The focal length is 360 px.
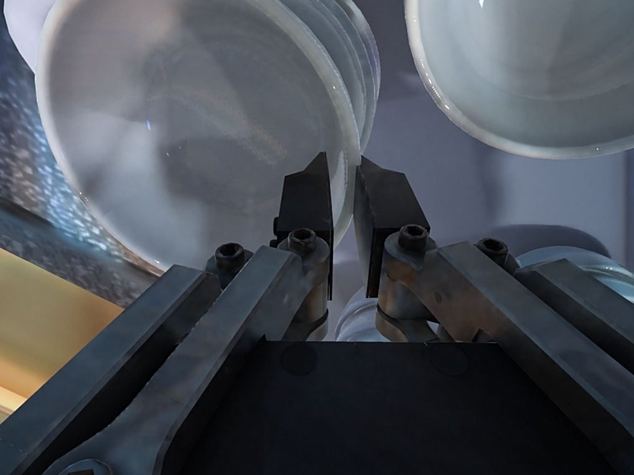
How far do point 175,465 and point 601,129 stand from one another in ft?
0.532

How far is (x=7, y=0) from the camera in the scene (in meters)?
0.148

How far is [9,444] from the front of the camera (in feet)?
0.105

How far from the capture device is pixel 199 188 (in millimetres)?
170

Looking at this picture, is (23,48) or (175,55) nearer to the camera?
(175,55)

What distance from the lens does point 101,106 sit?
134 millimetres

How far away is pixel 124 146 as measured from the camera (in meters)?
0.149

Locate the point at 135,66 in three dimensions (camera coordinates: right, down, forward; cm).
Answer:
(-7.1, -6.7, 13.5)

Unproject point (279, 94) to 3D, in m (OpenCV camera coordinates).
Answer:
(-0.015, -0.058, 0.143)

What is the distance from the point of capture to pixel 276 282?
0.049 meters

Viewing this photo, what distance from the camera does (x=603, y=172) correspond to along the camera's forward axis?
0.259m

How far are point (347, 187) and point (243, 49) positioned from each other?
0.072m

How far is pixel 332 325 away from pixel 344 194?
10.27 inches

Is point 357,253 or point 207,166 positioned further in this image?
point 357,253

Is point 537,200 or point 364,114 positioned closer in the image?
point 364,114

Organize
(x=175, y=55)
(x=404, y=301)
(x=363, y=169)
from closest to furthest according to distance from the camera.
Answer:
1. (x=404, y=301)
2. (x=363, y=169)
3. (x=175, y=55)

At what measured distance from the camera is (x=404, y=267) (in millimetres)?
64

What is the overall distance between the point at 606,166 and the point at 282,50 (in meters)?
0.254

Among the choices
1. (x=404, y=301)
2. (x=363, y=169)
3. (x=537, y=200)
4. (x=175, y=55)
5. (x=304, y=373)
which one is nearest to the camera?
(x=304, y=373)

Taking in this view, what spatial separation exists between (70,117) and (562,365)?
6.12 inches

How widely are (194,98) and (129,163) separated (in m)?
0.040

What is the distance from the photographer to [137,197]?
0.154 m

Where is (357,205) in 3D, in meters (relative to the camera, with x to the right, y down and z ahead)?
(0.011, -0.009, 0.102)
